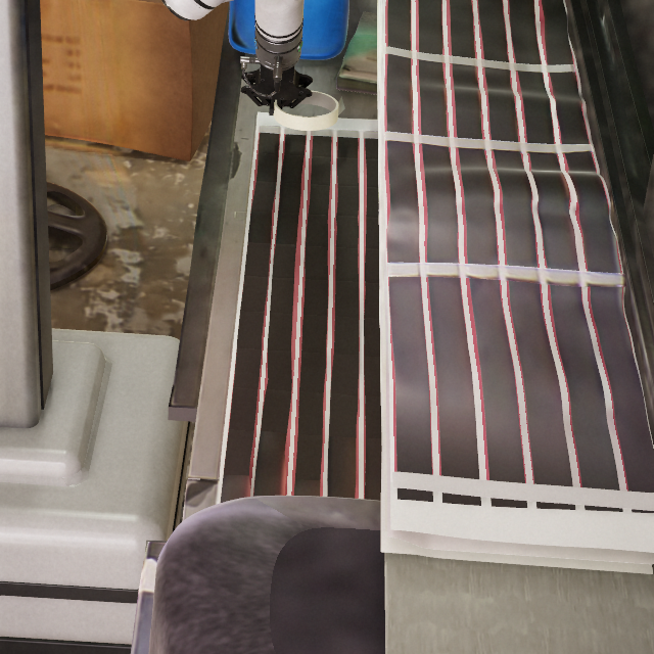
* **dist the cream masking tape roll at (306, 123) to the black strip at (250, 298) (m):** 0.34
* **the cream masking tape roll at (306, 123) distance from lens (m):** 2.29
* **estimated depth of the black strip at (250, 298) (m):** 2.05
